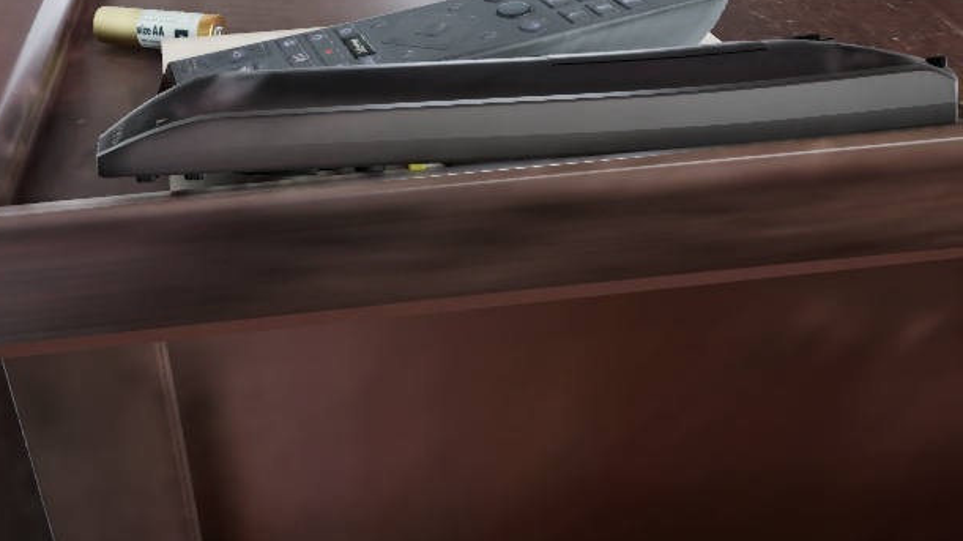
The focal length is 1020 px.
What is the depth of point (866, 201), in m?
0.25
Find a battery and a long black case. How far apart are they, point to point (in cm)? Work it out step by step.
Battery: pixel (117, 26), depth: about 37.5 cm
Long black case: pixel (710, 106), depth: about 23.7 cm
Difference across the image: about 17.6 cm
Depth difference = 37.5 - 23.7 = 13.8 cm
Straight-line distance = sqrt(difference across the image^2 + depth difference^2) = sqrt(17.6^2 + 13.8^2) = 22.4 cm
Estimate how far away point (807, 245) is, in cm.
26.1
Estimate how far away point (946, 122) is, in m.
0.24
